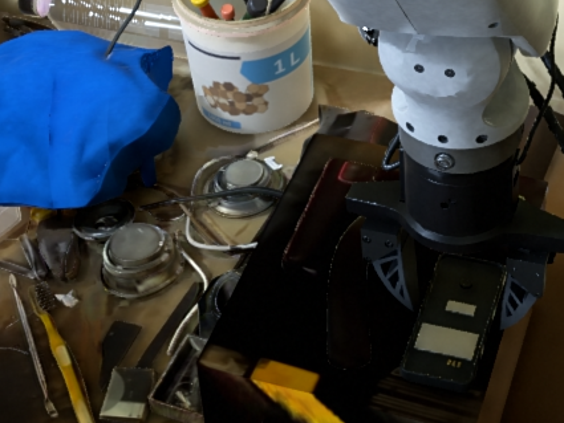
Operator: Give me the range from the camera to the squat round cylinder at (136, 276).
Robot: 3.9 feet
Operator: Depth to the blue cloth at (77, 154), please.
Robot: 4.0 feet
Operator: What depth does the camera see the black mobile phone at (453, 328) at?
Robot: 3.2 feet
